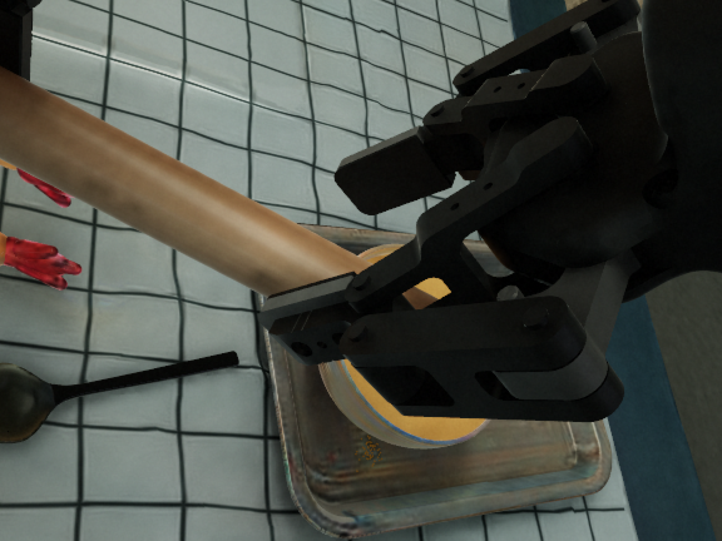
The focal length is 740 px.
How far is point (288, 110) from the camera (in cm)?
50.7
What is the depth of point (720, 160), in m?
0.13
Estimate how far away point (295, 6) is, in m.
0.55
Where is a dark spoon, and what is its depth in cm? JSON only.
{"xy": [14, 395], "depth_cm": 33.5}
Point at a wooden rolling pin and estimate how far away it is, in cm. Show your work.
Pixel: (151, 180)
Edge pixels: (128, 225), (166, 154)
Size in pixels = √((166 − 128)² + (225 − 154)²) = 81 px
Physical size ≈ 2.7 cm
Depth = focal length × physical size ÷ size in pixels = 740 × 2.7 ÷ 81 = 24.7 cm
